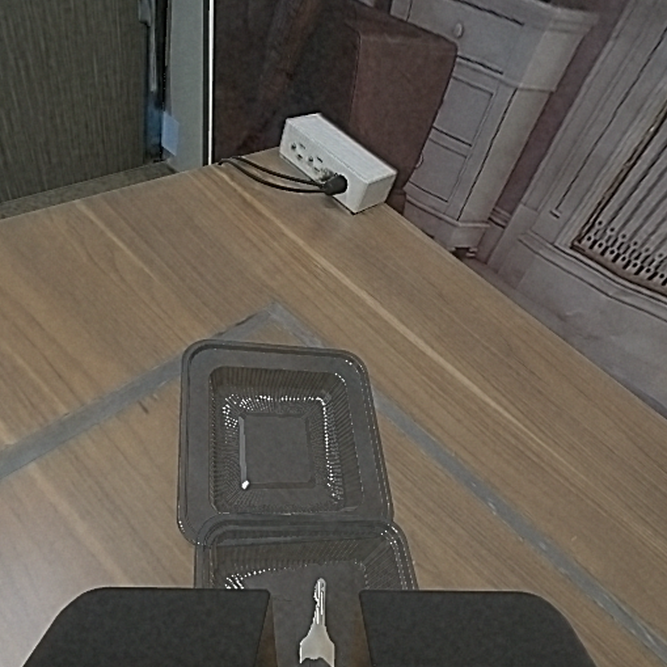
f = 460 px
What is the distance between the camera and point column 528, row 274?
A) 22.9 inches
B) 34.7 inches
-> A
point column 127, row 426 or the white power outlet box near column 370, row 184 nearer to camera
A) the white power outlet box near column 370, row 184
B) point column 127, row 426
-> B
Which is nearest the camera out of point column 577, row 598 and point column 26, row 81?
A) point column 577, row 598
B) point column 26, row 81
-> A
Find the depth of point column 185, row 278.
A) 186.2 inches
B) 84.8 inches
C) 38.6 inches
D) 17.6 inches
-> D
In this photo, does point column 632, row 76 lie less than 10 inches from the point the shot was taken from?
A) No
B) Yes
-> A
